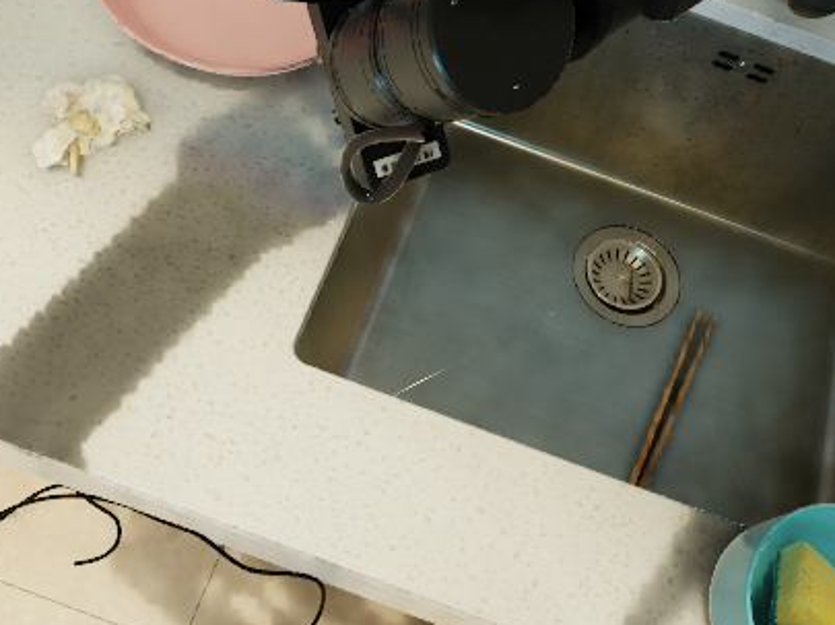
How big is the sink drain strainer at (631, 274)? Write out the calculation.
Physical size: about 7.6 cm
Opposite edges: (587, 274), (661, 274)
Size in pixels = 661 - 587 = 74 px
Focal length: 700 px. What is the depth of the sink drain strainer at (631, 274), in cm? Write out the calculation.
Depth = focal length * physical size / size in pixels = 700 * 7.6 / 74 = 71.9 cm
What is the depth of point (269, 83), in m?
0.47
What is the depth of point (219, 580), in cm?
115.2
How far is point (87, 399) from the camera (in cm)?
38.9
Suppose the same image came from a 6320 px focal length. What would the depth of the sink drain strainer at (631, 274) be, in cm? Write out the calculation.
Depth = focal length * physical size / size in pixels = 6320 * 7.6 / 74 = 649.1 cm
